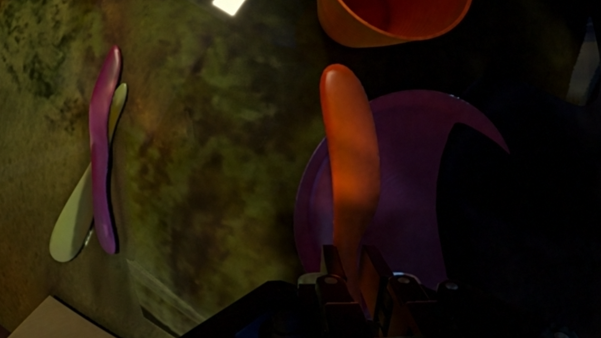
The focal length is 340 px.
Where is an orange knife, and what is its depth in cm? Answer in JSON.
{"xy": [356, 212], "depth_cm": 15.7}
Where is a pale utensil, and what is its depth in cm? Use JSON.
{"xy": [64, 229], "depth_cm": 25.3}
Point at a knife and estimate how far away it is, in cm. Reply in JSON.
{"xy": [96, 117], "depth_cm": 22.4}
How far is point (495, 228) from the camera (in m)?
0.246
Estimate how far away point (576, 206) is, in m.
0.204
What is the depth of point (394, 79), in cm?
23.5
